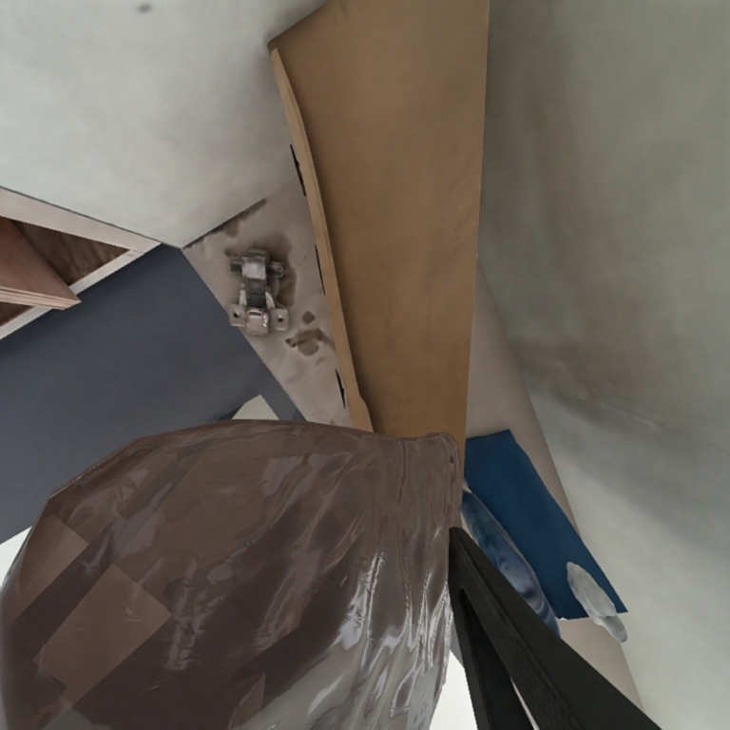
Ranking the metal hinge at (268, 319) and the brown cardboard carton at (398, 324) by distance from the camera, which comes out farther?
the metal hinge

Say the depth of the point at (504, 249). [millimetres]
approximately 249mm

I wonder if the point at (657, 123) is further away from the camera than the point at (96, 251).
nope

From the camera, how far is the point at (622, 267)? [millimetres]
approximately 162mm

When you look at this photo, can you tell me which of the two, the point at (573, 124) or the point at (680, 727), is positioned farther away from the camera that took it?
the point at (680, 727)

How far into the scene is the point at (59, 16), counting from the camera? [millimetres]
approximately 81mm

